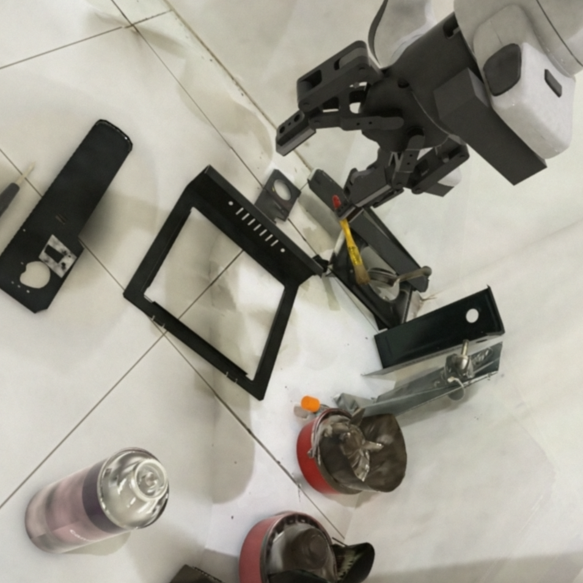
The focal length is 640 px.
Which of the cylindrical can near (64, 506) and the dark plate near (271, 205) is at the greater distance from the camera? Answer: The dark plate
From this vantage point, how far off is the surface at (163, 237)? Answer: Approximately 94.0 cm
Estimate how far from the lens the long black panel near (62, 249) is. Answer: Approximately 80.8 cm
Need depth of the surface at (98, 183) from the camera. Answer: Approximately 89.4 cm
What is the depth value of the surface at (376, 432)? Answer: Approximately 99.5 cm
